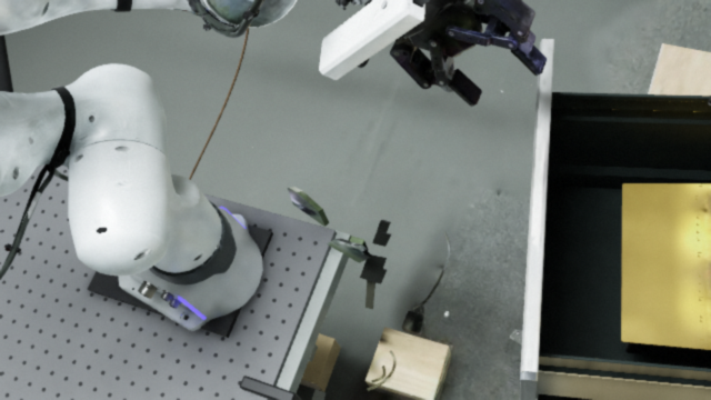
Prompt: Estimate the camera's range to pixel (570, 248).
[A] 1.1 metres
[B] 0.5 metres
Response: A

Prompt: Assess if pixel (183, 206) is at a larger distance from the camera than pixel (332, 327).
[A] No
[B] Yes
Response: A

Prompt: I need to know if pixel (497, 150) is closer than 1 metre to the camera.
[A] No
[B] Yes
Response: A

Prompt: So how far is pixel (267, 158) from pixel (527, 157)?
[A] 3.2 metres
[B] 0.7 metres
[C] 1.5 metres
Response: B

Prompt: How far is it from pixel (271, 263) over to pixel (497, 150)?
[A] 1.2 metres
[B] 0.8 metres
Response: A

